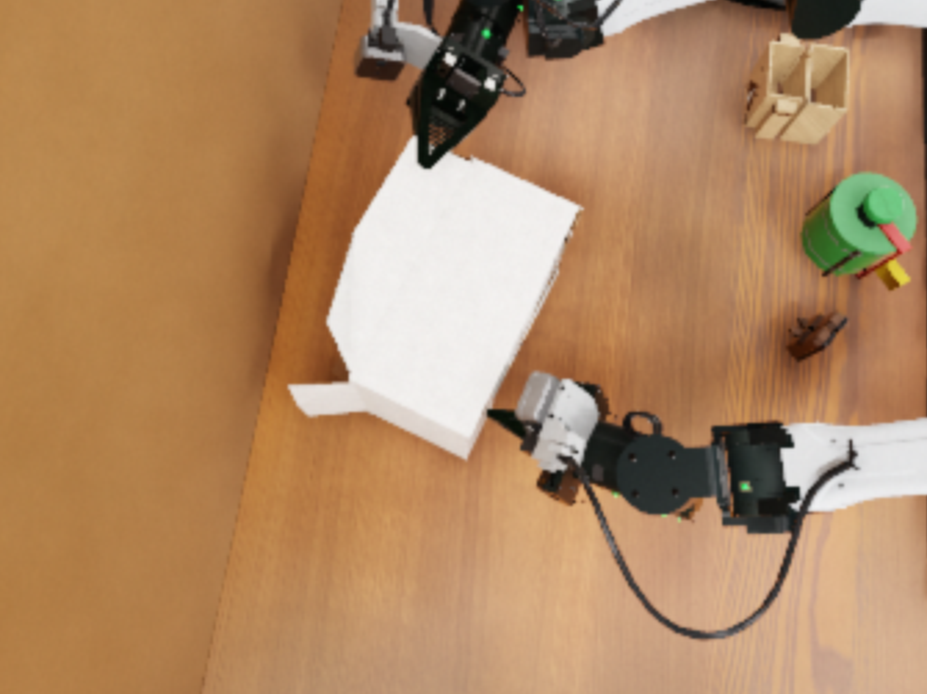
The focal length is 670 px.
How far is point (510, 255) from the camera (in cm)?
61.8
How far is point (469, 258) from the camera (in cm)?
61.6
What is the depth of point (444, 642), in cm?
67.5
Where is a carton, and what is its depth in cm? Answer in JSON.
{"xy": [427, 277], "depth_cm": 60.9}
